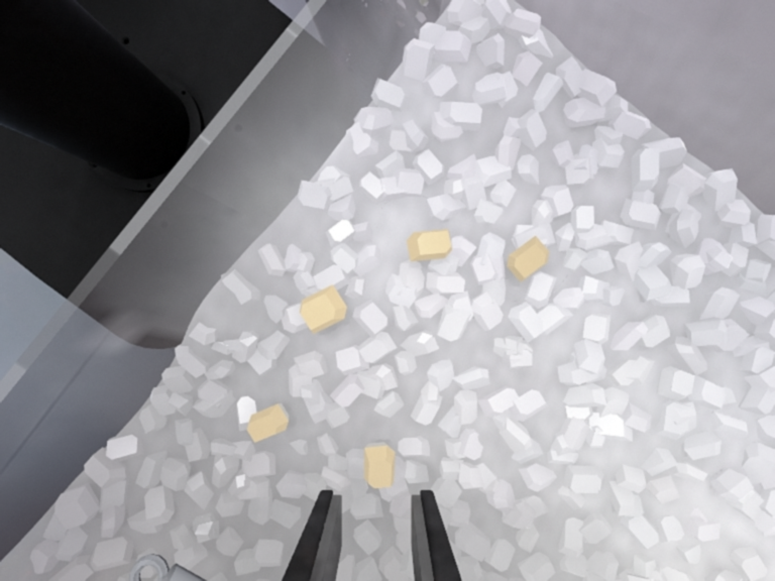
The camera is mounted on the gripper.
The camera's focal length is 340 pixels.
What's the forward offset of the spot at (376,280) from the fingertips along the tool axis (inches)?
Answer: 1.2in
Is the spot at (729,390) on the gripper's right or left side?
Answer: right
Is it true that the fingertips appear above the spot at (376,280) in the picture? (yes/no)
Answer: no
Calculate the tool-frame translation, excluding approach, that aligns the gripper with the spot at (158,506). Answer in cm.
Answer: left: 9.3cm / down: 1.4cm
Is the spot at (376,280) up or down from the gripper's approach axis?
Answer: up
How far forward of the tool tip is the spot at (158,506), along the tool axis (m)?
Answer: 0.029m
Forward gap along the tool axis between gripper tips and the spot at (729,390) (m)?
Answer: 0.023m
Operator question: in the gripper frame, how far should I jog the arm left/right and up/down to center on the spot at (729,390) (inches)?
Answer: right: 5.6in / up: 1.4in
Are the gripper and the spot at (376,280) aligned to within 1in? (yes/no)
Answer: no
